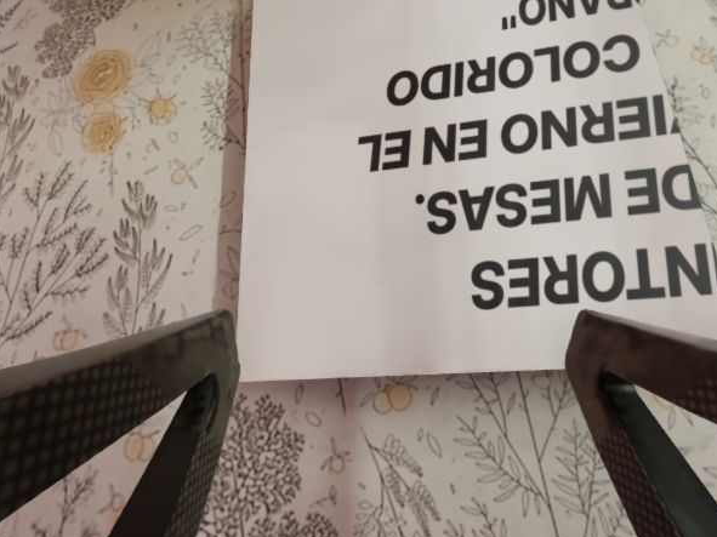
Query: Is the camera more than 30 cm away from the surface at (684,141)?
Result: no
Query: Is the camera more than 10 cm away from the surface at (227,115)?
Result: yes
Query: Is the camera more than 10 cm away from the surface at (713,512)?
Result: no
